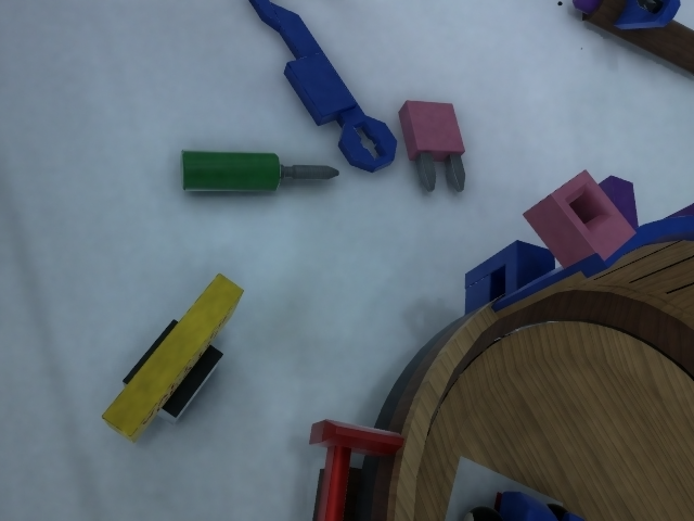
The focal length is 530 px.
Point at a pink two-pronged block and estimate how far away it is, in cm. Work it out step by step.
Pixel: (428, 122)
Edge pixels: (407, 152), (461, 139)
Apparent size = √((461 − 407)² + (152 − 139)²) = 56 px
Actual size ≈ 3.1 cm
Distance from the camera = focal length × actual size / apparent size = 530 × 3.1 / 56 = 29.3 cm
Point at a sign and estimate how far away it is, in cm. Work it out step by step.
Pixel: (151, 384)
Edge pixels: (123, 436), (236, 285)
Apparent size = √((236 − 123)² + (436 − 285)²) = 189 px
Actual size ≈ 5.4 cm
Distance from the camera = focal length × actual size / apparent size = 530 × 5.4 / 189 = 15.1 cm
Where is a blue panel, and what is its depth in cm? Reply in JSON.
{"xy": [570, 226], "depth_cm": 14.4}
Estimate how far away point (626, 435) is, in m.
0.216
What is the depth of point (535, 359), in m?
0.214
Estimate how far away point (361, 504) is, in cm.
17.5
